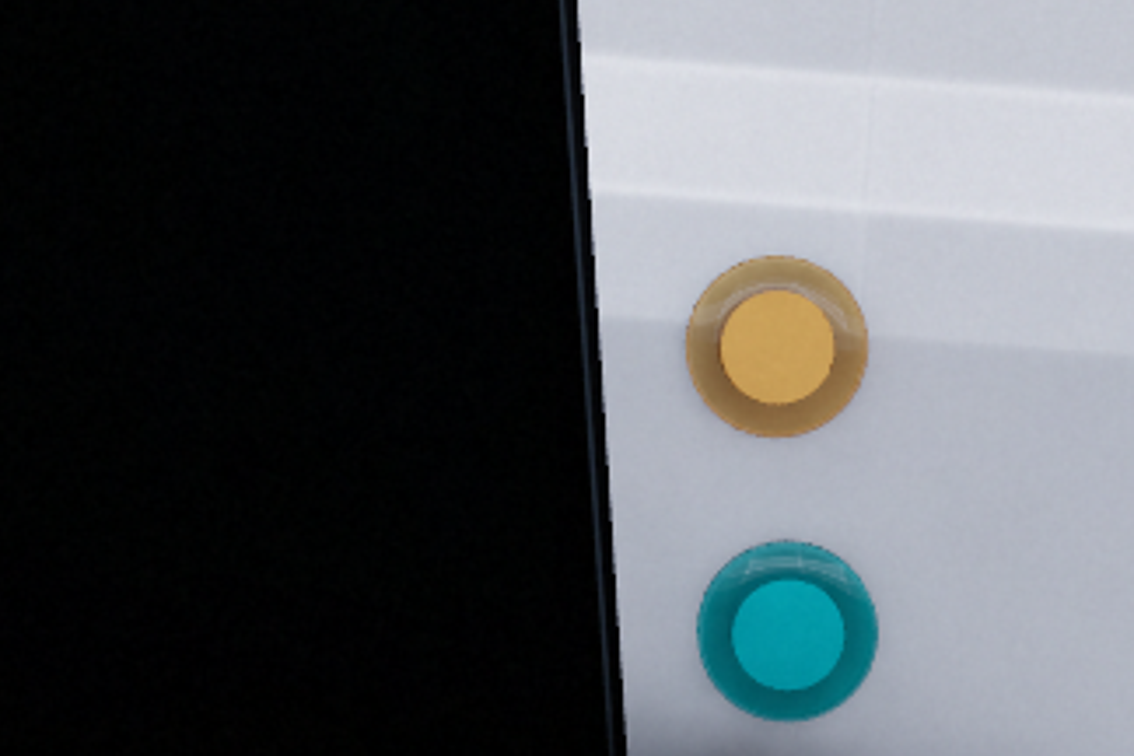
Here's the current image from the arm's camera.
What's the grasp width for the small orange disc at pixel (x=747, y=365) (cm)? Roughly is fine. ~3cm
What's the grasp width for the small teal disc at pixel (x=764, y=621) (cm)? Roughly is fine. ~3cm
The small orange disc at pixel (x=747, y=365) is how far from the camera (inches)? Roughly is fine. ~9in
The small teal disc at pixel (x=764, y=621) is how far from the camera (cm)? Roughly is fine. ~22cm
